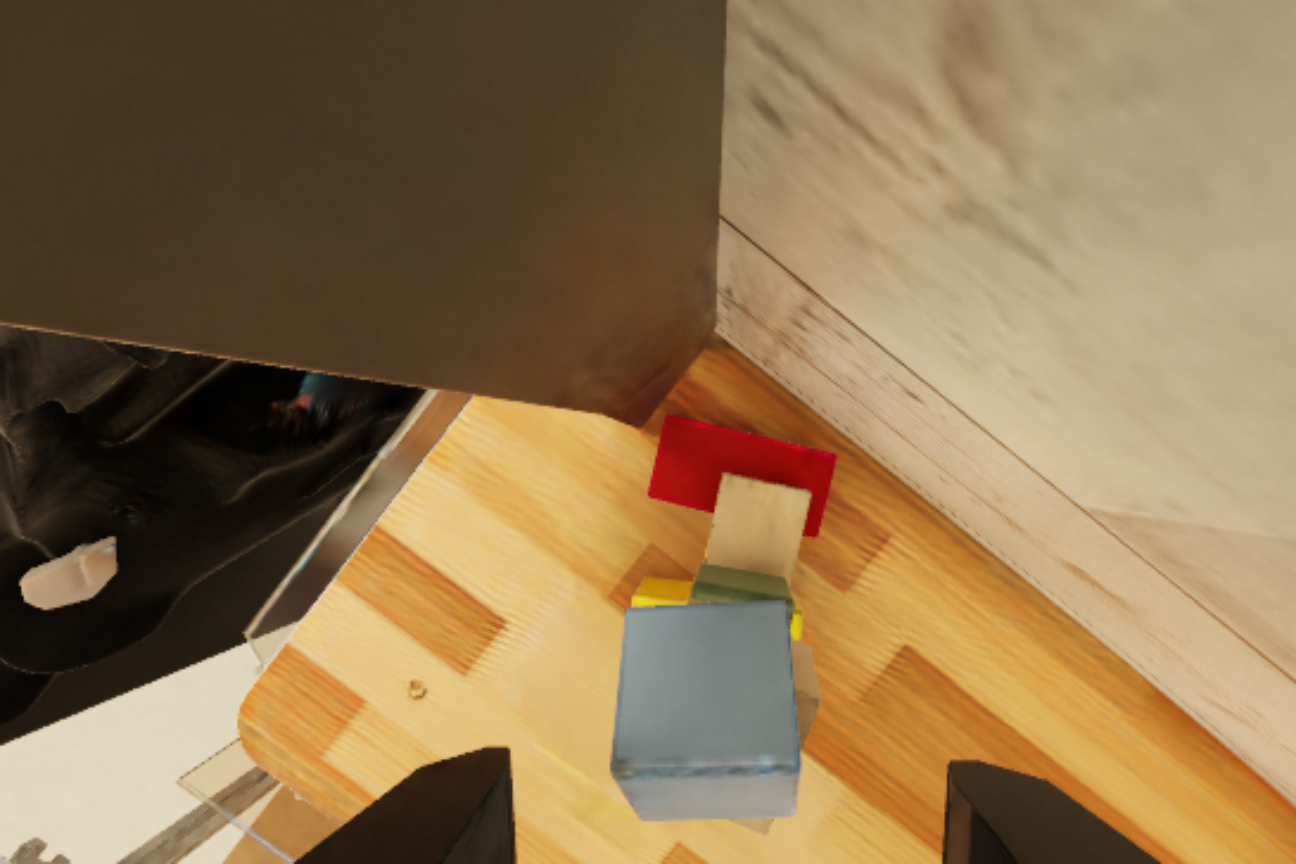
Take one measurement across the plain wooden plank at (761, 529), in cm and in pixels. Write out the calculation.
Physical span ≈ 2.9 cm
Edges: (712, 518), (801, 538)
Apparent span = √((801 − 712)² + (538 − 518)²) = 91 px
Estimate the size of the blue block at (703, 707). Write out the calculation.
Physical span ≈ 3.8 cm
Edges: (701, 603), (707, 818)
Apparent span = √((707 − 701)² + (818 − 603)²) = 215 px
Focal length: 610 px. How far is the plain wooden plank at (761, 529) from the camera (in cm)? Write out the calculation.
Distance from the camera = focal length × physical span ÷ apparent span = 610 × 2.9 ÷ 91 = 19.4 cm
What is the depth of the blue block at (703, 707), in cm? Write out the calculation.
Distance from the camera = focal length × physical span ÷ apparent span = 610 × 3.8 ÷ 215 = 10.8 cm
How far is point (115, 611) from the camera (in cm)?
32.7
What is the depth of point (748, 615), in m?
0.11
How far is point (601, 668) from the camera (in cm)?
24.1
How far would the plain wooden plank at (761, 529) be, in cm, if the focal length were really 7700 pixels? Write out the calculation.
Distance from the camera = focal length × physical span ÷ apparent span = 7700 × 2.9 ÷ 91 = 245.4 cm
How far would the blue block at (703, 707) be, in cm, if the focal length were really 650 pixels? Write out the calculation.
Distance from the camera = focal length × physical span ÷ apparent span = 650 × 3.8 ÷ 215 = 11.5 cm
